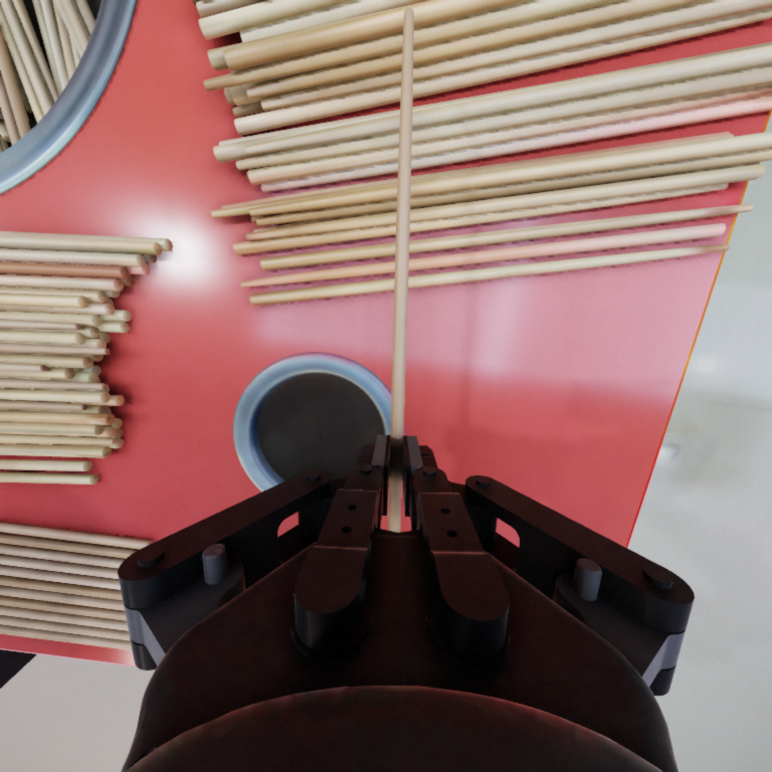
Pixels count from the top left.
the chopstick at (17, 33) left/right of gripper = left
axial distance tip to the chopstick at (17, 33) = 0.112 metres
Tool tip up/down in camera frame to the chopstick at (17, 33) = up
